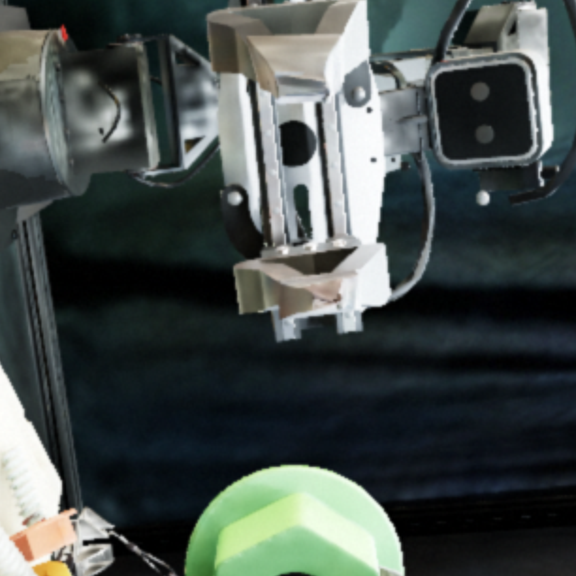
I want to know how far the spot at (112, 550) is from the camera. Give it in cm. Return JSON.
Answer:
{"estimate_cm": 86.4}
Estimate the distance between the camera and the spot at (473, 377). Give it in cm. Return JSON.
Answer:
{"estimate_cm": 82.0}
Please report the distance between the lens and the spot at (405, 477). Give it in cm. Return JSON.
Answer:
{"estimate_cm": 86.0}
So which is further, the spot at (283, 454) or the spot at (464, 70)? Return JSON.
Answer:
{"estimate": "spot at (283, 454)"}
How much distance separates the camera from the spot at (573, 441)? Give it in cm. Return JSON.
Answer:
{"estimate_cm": 84.4}
